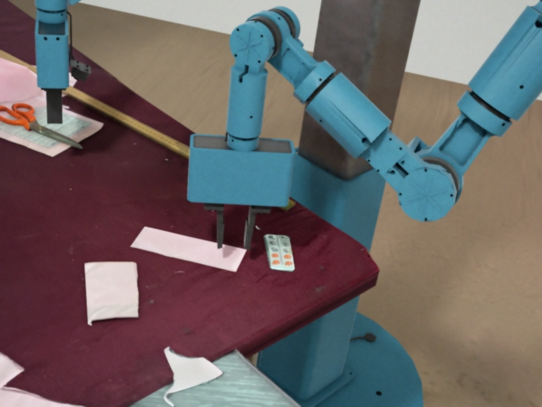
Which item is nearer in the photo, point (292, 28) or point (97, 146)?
point (292, 28)

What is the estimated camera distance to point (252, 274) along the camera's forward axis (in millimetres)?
1154

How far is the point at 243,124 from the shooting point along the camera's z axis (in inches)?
40.70

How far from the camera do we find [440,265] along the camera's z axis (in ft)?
8.787

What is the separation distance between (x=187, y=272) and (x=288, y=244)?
0.175m

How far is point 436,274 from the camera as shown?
2.635m

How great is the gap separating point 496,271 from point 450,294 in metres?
0.245

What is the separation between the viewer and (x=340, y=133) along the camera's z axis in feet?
3.315

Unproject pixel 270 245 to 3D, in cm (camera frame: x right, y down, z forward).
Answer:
(-0.1, 6.5, 121.5)

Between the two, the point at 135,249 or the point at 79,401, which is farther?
the point at 135,249

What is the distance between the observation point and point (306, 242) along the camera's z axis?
1239mm

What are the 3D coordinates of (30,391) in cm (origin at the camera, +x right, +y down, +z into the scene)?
(-28.0, 21.8, 91.6)

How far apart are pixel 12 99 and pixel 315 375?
2.717ft

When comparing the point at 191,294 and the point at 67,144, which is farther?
the point at 67,144

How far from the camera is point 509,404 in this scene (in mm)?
2160

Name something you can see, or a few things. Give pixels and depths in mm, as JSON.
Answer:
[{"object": "white curved fabric scrap", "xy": [204, 371], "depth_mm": 972}, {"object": "orange handled scissors", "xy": [21, 116], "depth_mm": 1448}, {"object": "blister pack", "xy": [276, 256], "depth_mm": 1190}, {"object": "long yellow ruler", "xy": [178, 150], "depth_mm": 1425}, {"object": "pale pink fabric strip", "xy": [163, 241], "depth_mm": 1193}, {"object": "pinkish white fabric square", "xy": [106, 298], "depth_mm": 1059}]

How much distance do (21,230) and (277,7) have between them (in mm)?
501

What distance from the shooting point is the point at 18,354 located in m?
0.963
